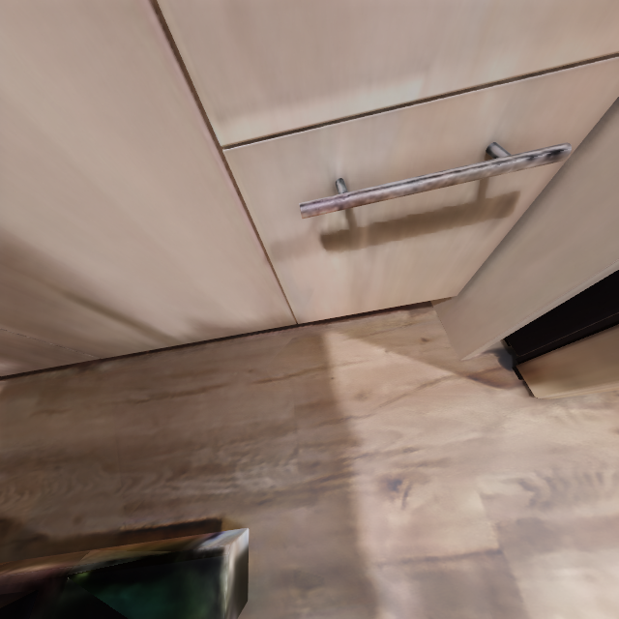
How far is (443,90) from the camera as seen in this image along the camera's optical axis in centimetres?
14.3

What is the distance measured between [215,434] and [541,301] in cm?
55.4

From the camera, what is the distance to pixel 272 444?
402 mm

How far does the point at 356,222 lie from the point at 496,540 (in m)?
0.477

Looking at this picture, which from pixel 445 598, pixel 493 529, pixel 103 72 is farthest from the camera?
pixel 493 529

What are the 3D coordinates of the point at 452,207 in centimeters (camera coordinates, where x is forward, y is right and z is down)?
(22.4, 15.0, -10.7)

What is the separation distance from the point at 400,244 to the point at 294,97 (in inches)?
7.17

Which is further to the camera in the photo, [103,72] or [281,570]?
[281,570]

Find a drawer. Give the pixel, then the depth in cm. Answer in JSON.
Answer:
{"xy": [440, 182], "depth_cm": 16.3}

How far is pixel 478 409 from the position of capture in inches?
15.04

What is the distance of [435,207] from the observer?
22.2cm

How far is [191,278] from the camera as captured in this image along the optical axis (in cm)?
26.7

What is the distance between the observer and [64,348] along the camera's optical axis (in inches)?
15.02

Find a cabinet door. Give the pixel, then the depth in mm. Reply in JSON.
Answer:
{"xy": [33, 350], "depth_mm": 374}

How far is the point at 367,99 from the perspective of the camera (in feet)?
0.467

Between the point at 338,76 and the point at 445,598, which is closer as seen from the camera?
the point at 338,76

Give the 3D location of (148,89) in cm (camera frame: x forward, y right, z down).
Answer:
(12.7, -9.6, -13.1)

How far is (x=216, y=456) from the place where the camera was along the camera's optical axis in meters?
0.406

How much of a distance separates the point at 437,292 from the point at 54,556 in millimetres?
786
